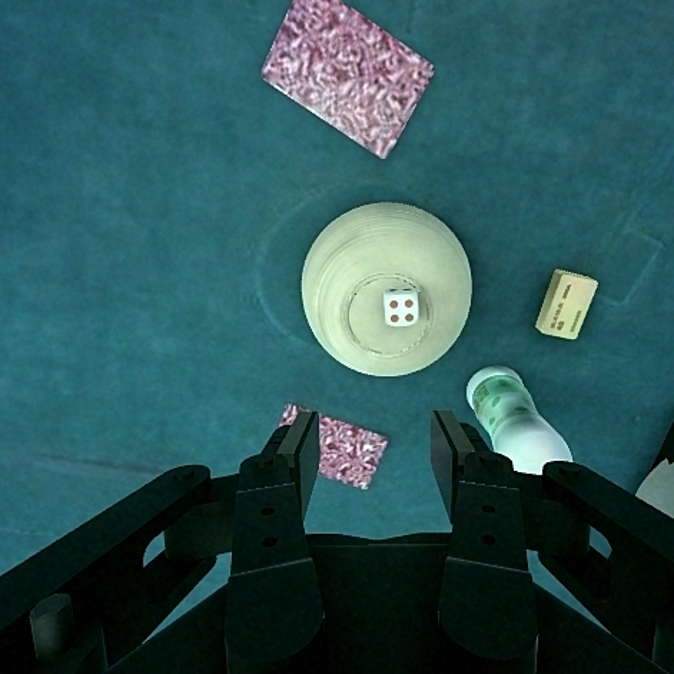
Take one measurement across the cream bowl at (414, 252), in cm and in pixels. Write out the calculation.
Physical size ≈ 10.7 cm
Edge pixels: (387, 201), (387, 375)
Size in pixels = 375 - 201 = 174 px
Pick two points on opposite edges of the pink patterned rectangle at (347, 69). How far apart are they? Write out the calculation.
Physical size ≈ 8.6 cm
Edge pixels: (281, 25), (411, 112)
Size in pixels = √((411 - 281)² + (112 - 25)²) = 156 px
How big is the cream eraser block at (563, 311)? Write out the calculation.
Physical size ≈ 4.3 cm
Edge pixels: (554, 336), (577, 275)
Size in pixels = √((577 - 554)² + (336 - 275)²) = 65 px
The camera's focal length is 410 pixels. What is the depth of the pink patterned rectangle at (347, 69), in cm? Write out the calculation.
Depth = focal length · physical size / size in pixels = 410 · 8.6 / 156 = 22.6 cm
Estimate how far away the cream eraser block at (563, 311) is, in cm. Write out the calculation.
Depth = focal length · physical size / size in pixels = 410 · 4.3 / 65 = 27.1 cm
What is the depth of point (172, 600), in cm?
9.0
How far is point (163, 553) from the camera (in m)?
0.102
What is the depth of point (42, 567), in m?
0.070
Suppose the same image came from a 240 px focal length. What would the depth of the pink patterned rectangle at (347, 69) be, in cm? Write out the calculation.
Depth = focal length · physical size / size in pixels = 240 · 8.6 / 156 = 13.2 cm
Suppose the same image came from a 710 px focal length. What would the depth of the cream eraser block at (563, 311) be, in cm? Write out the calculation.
Depth = focal length · physical size / size in pixels = 710 · 4.3 / 65 = 47.0 cm
